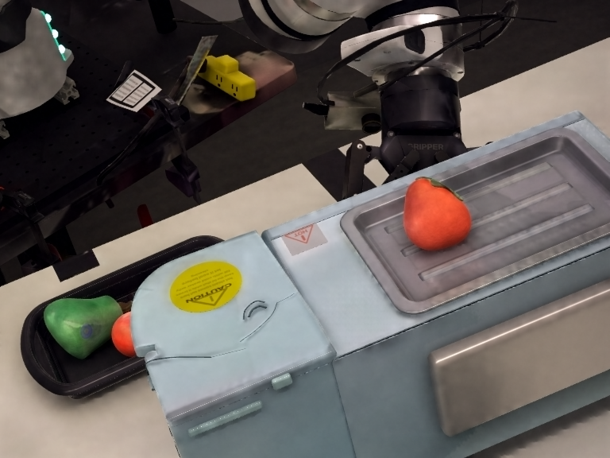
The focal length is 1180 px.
quick q: the spot at x=592, y=342 under 200 centimetres from the cam? Reply YES or NO. -> YES
What's the z-distance of the green pear @ x=71, y=328 from the camera? In cm, please. No need to be exact. -> 121 centimetres
What is the distance between the toy strawberry @ x=447, y=212 and the spot at x=187, y=53, measured point to point? In cm, please. No need to be exact. -> 81 centimetres
In this picture, how far from the camera is the toy strawberry @ x=447, y=212? In cm, please. No need to be exact. -> 96 centimetres
So how much further back is the spot at x=187, y=53 than the spot at x=531, y=392, then? In cm, please. No need to be exact. -> 70 centimetres
At what distance from the camera does the spot at x=310, y=126 appear? In cm, please. No need to be exact. -> 284 centimetres
what is distance of the spot at x=160, y=142 to the camera
In cm, please. No need to be exact. -> 153 centimetres
I need to know if the spot at x=152, y=324 is closer than 70 centimetres to the camera. Reply YES or NO. -> NO
